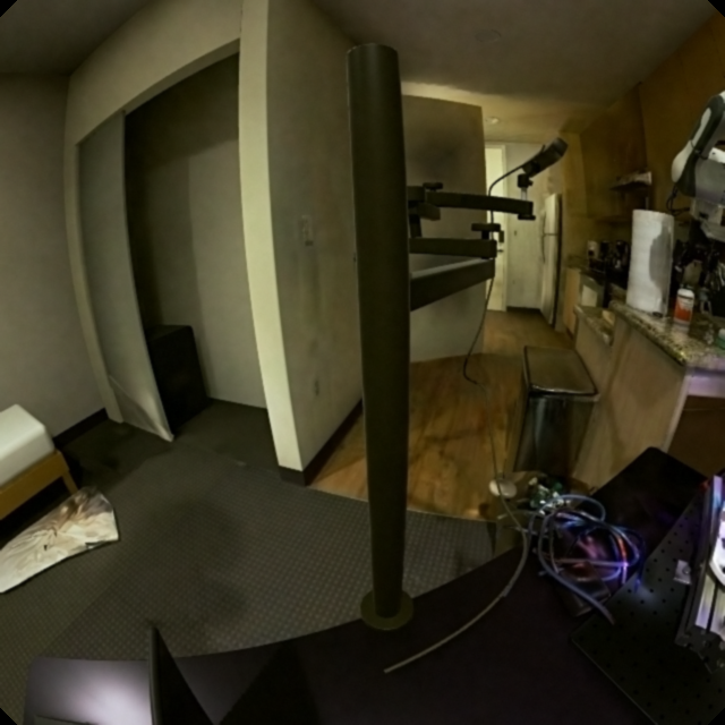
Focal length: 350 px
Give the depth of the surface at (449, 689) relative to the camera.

23.1 centimeters

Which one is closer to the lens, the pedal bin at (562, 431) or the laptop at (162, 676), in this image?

the laptop

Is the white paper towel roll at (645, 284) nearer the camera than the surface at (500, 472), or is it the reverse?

the white paper towel roll at (645, 284)

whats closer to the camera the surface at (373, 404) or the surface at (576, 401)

the surface at (373, 404)

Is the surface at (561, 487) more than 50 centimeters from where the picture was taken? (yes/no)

yes

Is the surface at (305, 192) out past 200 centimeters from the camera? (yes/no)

no

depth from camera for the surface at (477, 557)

113.6 centimeters

